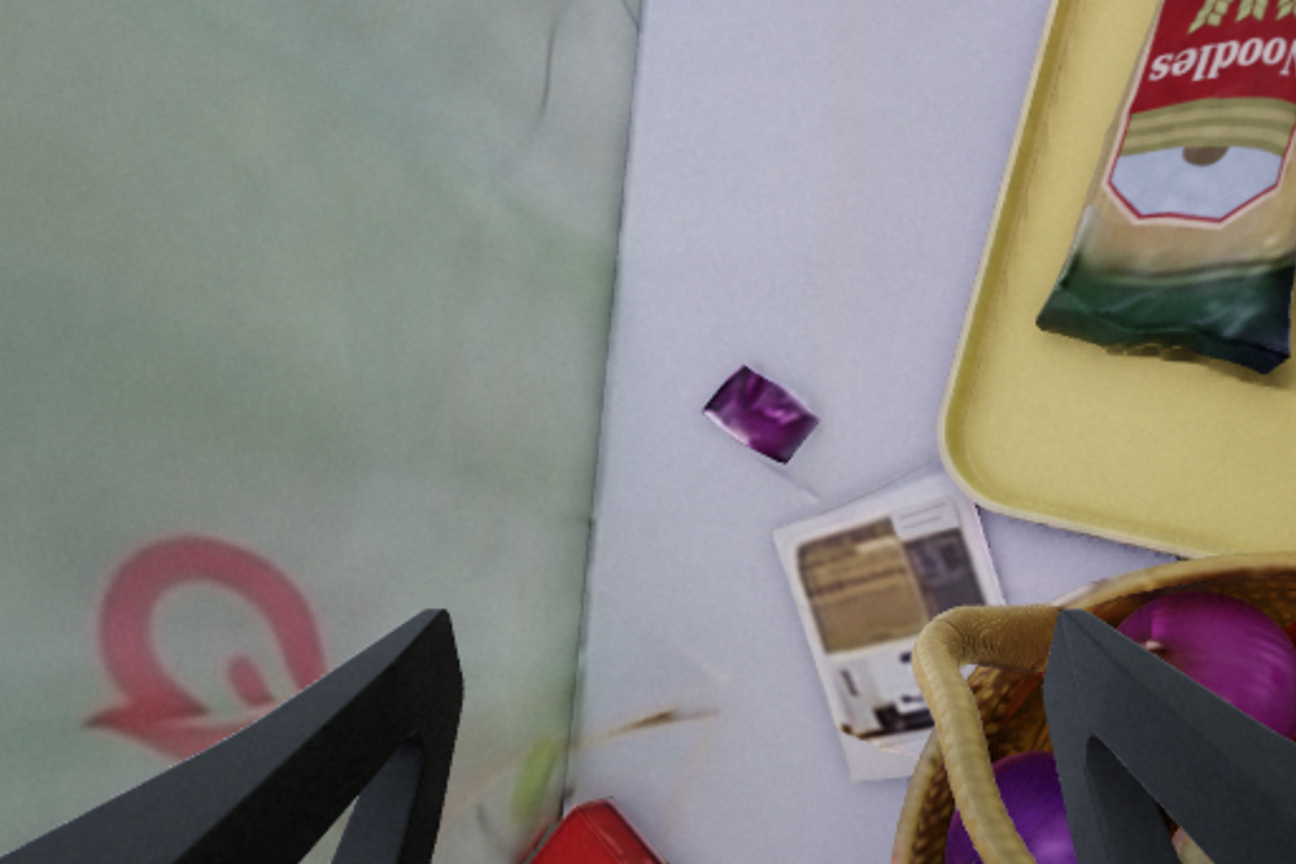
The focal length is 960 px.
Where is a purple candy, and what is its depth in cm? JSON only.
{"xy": [746, 408], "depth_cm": 50.6}
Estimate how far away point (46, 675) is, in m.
0.25
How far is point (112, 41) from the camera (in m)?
0.29
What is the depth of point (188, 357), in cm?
30.3
